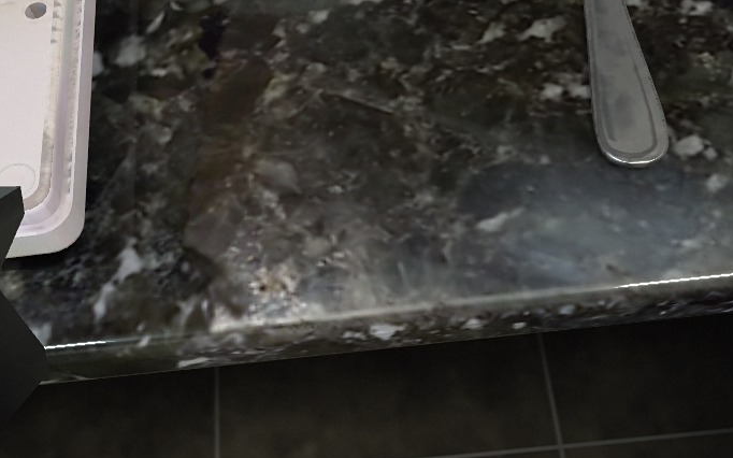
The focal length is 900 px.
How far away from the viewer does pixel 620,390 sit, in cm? 106.6 centimeters.
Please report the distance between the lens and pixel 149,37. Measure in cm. 31.4 centimeters.
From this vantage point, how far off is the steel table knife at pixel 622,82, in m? 0.288 meters.
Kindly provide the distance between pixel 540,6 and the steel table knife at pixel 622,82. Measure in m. 0.043 meters.
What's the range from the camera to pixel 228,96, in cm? 29.9 centimeters.
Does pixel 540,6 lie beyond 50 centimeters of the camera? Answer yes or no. No.
